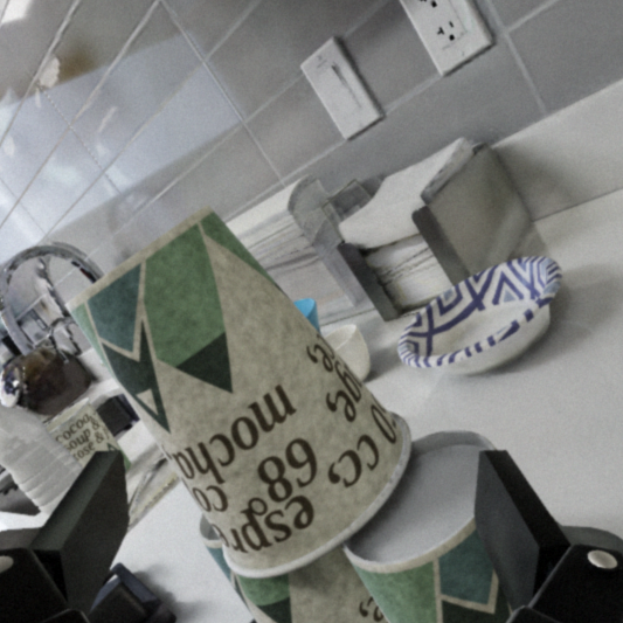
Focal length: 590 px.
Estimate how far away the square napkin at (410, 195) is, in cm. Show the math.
Actual span ~ 16.9 cm
Edges: (359, 248), (466, 139)
Apparent span = sqrt((466 - 359)**2 + (248 - 139)**2) = 153 px
Distance from the camera = focal length * actual span / apparent span = 590 * 16.9 / 153 = 65.2 cm
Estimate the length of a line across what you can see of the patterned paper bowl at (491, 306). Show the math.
Actual span ~ 13.3 cm
Edges: (404, 362), (559, 284)
Apparent span = sqrt((559 - 404)**2 + (362 - 284)**2) = 174 px
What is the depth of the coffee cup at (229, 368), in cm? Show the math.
Actual span ~ 11.5 cm
Edges: (145, 247), (348, 538)
Apparent span = sqrt((348 - 145)**2 + (538 - 247)**2) = 355 px
Distance from the camera = focal length * actual span / apparent span = 590 * 11.5 / 355 = 19.1 cm
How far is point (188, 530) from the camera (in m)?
0.542
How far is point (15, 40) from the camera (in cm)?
109.0
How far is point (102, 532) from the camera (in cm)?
12.7
